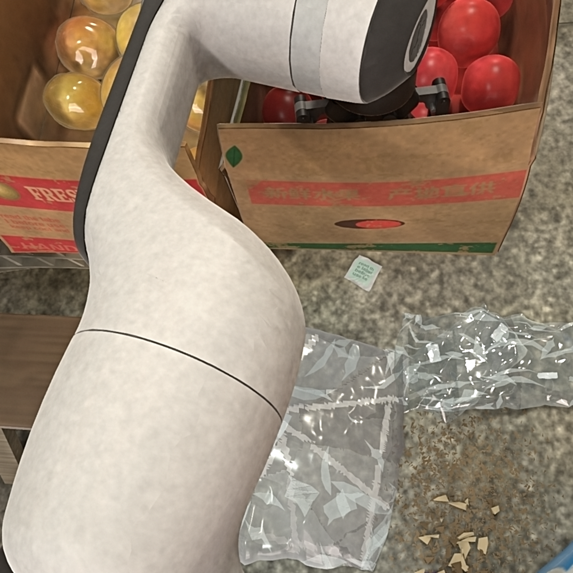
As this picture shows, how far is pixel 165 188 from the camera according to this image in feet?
1.21

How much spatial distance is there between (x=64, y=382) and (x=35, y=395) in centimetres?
55.7

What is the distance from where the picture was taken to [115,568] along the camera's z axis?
28.6 centimetres

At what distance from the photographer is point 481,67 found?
777 millimetres

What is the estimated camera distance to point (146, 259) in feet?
1.11

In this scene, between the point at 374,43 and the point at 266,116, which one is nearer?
the point at 374,43

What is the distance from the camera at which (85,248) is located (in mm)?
386

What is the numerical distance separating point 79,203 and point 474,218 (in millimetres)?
468

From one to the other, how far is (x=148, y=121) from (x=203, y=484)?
20.7 centimetres

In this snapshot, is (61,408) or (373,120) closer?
(61,408)

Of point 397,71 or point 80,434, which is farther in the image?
point 397,71

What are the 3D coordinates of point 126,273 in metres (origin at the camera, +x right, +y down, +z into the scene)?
(-0.073, -0.006, 0.337)

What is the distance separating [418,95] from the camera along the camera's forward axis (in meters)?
0.64

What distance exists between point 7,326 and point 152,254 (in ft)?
1.97

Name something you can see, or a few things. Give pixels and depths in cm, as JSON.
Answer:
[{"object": "tomato", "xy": [484, 91], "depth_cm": 77.5}, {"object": "clear plastic wrappers", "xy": [436, 364], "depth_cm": 99.9}]

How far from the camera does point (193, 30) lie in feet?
1.47

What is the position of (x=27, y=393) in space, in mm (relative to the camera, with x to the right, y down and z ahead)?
(-296, 122, 839)

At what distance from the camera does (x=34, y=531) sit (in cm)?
29.1
